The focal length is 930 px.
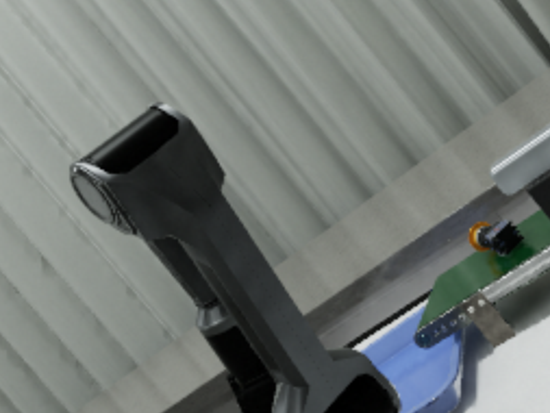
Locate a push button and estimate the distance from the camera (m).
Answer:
(492, 235), 1.125 m

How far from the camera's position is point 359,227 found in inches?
73.59

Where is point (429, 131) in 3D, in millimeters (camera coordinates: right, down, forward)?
(336, -163, 1998)

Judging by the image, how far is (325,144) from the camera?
216.2 centimetres

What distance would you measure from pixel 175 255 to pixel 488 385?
1.410 ft

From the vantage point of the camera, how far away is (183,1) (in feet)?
6.877

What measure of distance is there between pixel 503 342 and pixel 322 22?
1.112 metres

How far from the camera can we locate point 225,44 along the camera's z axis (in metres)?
2.113

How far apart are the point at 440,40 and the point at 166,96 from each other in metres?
0.683

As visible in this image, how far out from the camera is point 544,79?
70.05 inches

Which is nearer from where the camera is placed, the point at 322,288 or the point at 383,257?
the point at 383,257

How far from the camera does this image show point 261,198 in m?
2.188

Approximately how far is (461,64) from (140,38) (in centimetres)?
75.0

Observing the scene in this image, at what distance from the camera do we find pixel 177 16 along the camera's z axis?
6.914 ft

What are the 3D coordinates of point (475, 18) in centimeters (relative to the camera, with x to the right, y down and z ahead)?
(42.5, -39.9, 192.8)

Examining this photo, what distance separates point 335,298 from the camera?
1.516 m
